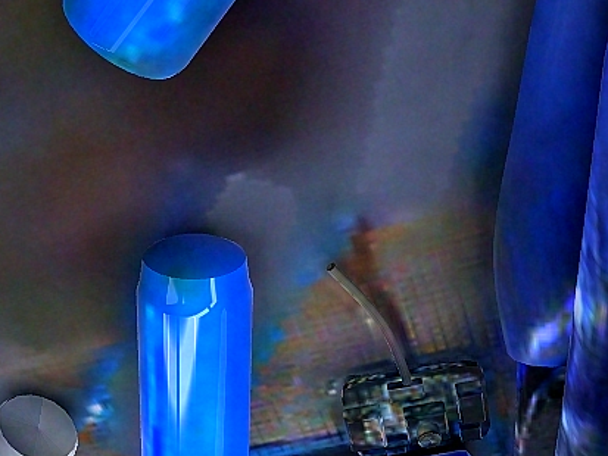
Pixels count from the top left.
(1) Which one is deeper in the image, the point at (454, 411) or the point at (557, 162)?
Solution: the point at (454, 411)
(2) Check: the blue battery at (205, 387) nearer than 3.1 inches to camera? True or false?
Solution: false
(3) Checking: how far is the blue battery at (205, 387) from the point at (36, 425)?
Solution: ~1.2 inches
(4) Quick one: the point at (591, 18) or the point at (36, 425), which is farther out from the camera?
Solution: the point at (36, 425)
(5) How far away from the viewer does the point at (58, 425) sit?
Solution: ~5.8 inches
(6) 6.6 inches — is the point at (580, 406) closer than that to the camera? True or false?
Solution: true
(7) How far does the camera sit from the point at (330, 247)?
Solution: ~5.4 inches
